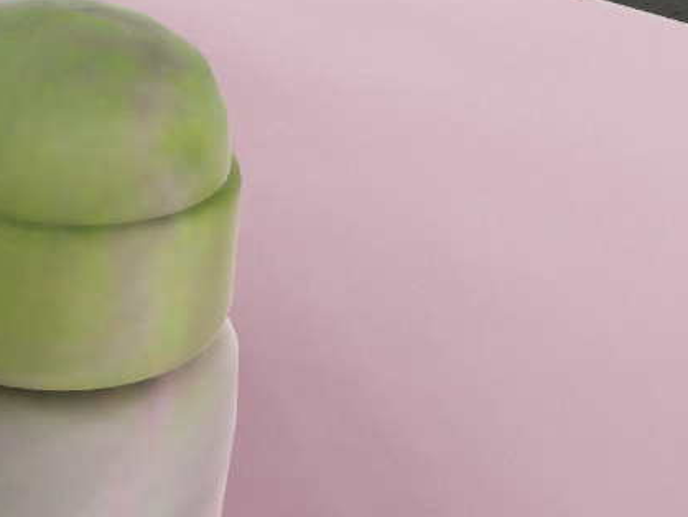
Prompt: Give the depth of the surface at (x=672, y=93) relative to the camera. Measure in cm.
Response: The camera is 45.5 centimetres from the surface at (x=672, y=93).

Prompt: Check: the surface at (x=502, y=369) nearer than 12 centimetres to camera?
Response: No.

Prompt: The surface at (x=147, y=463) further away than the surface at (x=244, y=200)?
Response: No.

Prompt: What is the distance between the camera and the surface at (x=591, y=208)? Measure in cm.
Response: About 34.5 centimetres from the camera.

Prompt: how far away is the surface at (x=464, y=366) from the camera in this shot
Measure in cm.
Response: About 25.6 centimetres from the camera.

